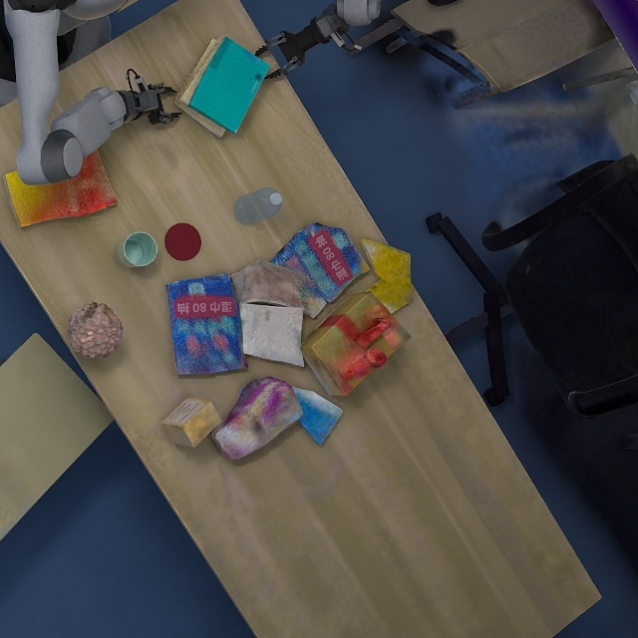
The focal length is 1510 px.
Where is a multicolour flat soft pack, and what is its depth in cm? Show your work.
Location: (319, 245)
Opposite edges: (295, 234), (346, 286)
Size in pixels = √((346 − 295)² + (286 − 234)²) = 73 px
Physical size ≈ 18.0 cm
Depth = focal length × physical size / size in pixels = 1510 × 18.0 / 73 = 372.3 cm
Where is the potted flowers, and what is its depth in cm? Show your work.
Location: (101, 323)
Opposite edges: (78, 352), (110, 308)
Size in pixels = √((110 − 78)² + (352 − 308)²) = 54 px
Physical size ≈ 12.4 cm
Depth = focal length × physical size / size in pixels = 1510 × 12.4 / 54 = 346.7 cm
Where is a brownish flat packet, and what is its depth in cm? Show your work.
Location: (255, 284)
Opposite edges: (230, 276), (318, 294)
Size in pixels = √((318 − 230)² + (294 − 276)²) = 90 px
Physical size ≈ 22.8 cm
Depth = focal length × physical size / size in pixels = 1510 × 22.8 / 90 = 382.5 cm
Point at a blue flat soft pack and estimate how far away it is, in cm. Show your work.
Location: (206, 326)
Opposite edges: (198, 278), (212, 372)
Size in pixels = √((212 − 198)² + (372 − 278)²) = 95 px
Physical size ≈ 22.8 cm
Depth = focal length × physical size / size in pixels = 1510 × 22.8 / 95 = 362.4 cm
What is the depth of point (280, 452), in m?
3.663
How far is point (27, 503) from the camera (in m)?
3.773
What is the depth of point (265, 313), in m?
3.646
